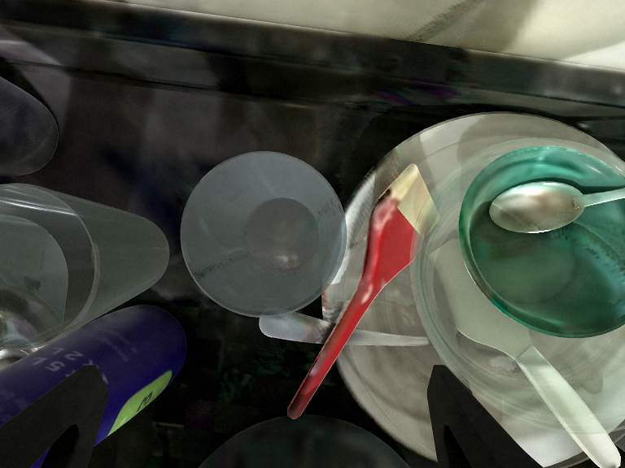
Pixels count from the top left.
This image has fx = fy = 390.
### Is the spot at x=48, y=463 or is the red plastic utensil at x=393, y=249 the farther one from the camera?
the red plastic utensil at x=393, y=249

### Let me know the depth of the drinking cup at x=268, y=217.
0.319 m

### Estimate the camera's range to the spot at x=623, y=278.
0.240 m

